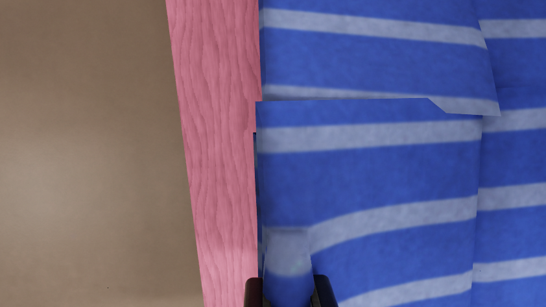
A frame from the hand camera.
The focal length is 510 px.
- true distance the spot at column 206, row 126 to the spot at column 256, row 250: 0.057 m
- farthest of the spot at column 505, row 154 and the spot at column 256, row 250: the spot at column 256, row 250
- the spot at column 412, row 248 camera depth: 0.163 m
- which farther the spot at column 206, row 126 vs the spot at column 344, row 96: the spot at column 206, row 126
- the spot at column 145, row 50 distance to camera: 0.307 m
- the spot at column 479, row 150 depth value: 0.169 m
- point-to-point distance the spot at column 344, row 96–the spot at column 505, row 154: 0.061 m
- 3D distance between the spot at column 412, row 248 and the spot at column 145, row 50: 0.210 m
